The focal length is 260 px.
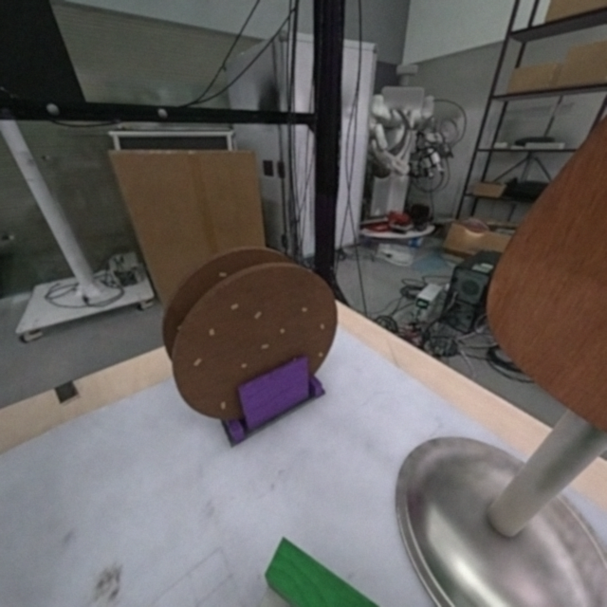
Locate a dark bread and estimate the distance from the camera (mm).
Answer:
(259, 342), 241 mm

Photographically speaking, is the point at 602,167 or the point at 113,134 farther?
the point at 113,134

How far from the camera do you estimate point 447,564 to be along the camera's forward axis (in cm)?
18.4

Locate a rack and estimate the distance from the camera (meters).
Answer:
[276,392], 0.274 meters

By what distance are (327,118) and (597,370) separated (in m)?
1.195

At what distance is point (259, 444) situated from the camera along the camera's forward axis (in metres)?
0.269

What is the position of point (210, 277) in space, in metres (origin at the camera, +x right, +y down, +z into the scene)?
(-0.087, -0.024, 0.242)

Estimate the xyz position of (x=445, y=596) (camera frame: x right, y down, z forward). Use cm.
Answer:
(9.5, 19.7, 17.5)

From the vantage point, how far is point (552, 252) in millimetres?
96

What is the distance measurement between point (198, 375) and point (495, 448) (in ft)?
0.960

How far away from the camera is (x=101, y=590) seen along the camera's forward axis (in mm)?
183

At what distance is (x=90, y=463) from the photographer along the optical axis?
258 mm

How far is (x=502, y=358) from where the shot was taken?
4.081ft

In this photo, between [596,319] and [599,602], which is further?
[599,602]

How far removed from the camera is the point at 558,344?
0.323 feet

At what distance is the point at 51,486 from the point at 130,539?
10.3 cm

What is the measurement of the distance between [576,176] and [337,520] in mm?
262

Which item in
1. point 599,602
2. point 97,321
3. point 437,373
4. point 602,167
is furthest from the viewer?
point 97,321

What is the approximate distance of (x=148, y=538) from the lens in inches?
8.16
